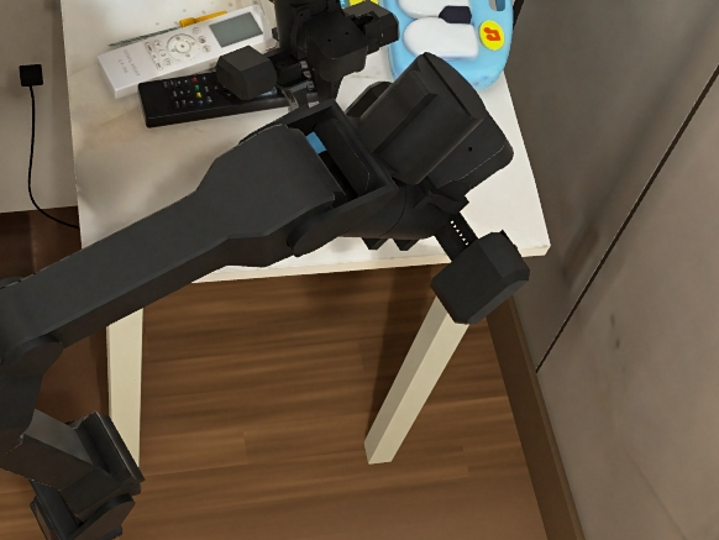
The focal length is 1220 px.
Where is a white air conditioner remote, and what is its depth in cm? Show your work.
Pixel: (161, 61)
Endpoints: (105, 77), (269, 23)
Size in the image = sqrt((269 - 105)^2 + (77 - 23)^2) = 173 px
Real size: about 19.5 cm
Depth = focal length * real size / size in the image = 1220 * 19.5 / 173 = 137.5 cm
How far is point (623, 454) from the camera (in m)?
1.601
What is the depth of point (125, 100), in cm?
131.0
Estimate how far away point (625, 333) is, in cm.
154.3
